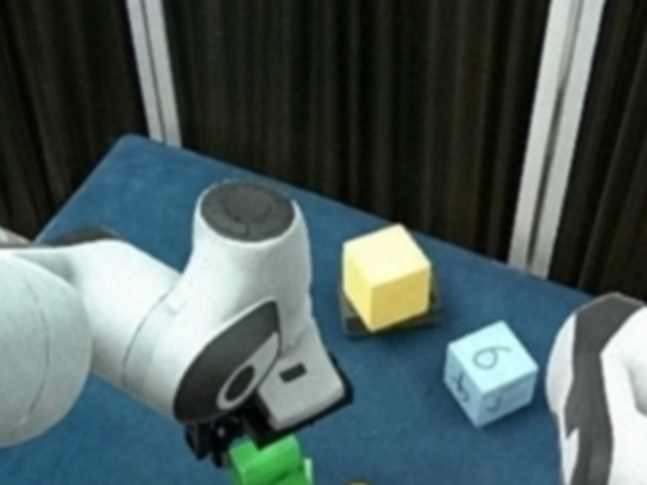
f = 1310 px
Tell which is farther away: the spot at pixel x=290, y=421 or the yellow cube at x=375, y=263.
The yellow cube at x=375, y=263
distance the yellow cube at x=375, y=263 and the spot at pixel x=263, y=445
~0.380 m
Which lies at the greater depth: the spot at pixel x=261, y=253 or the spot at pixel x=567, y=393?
The spot at pixel x=261, y=253
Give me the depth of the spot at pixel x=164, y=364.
~0.919 m
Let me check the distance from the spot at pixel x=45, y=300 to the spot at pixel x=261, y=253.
~0.240 m
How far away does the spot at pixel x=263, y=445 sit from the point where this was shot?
~1.051 m
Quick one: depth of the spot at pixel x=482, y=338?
~1.379 m
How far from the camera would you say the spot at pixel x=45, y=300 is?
~0.720 m
